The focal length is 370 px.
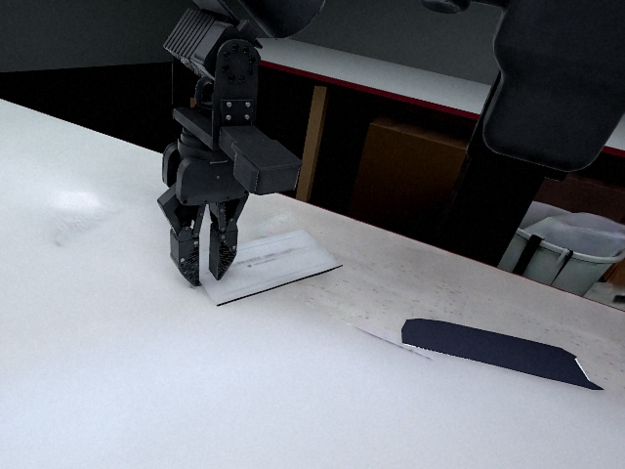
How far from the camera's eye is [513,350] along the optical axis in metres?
0.454

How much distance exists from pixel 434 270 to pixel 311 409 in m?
0.324

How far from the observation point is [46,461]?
271 millimetres

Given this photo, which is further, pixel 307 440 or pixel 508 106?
pixel 508 106

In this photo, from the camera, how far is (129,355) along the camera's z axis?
358mm

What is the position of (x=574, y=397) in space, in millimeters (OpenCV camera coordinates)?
(290, 180, 411)

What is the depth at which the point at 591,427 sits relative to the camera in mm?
381

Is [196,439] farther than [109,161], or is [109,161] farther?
[109,161]

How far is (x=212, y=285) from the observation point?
458 millimetres

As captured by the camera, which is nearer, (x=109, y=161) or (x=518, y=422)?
(x=518, y=422)

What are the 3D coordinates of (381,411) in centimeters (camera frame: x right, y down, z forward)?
(6.5, 16.8, 35.4)

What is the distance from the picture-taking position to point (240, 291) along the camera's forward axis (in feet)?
1.503

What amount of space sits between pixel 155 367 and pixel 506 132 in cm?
60.9

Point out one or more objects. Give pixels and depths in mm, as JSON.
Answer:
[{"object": "dark navy strip", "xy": [555, 360], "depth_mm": 452}]

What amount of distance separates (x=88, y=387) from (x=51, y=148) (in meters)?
0.578

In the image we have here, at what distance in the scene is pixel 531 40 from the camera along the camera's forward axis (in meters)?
0.522

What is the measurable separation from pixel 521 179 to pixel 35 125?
103.3 centimetres

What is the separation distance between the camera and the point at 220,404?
1.090 feet
